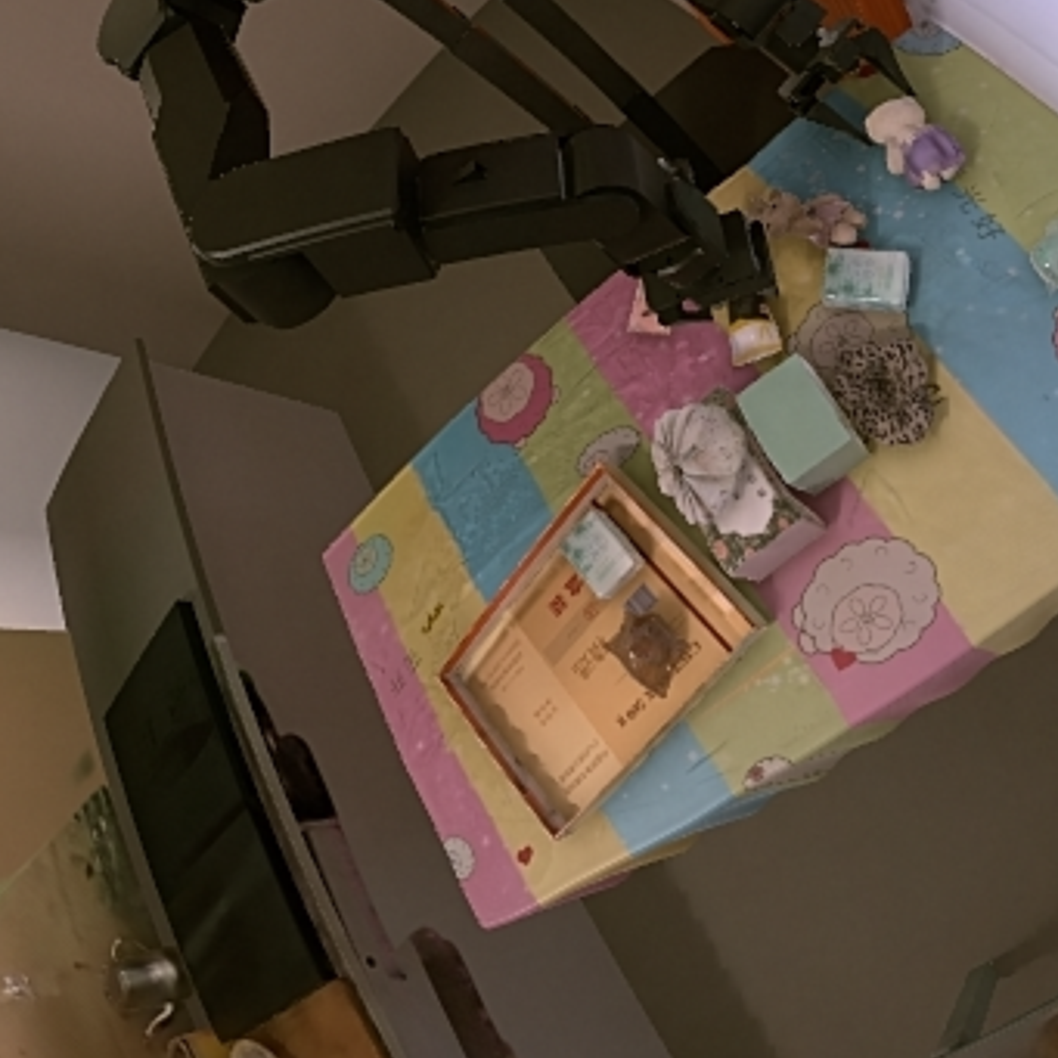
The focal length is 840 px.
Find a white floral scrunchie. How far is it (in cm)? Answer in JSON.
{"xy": [702, 442], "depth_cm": 71.2}
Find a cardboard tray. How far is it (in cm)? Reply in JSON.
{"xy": [535, 681], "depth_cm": 88.5}
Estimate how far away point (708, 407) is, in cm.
70.4
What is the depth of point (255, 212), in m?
0.50
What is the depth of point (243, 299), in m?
0.55
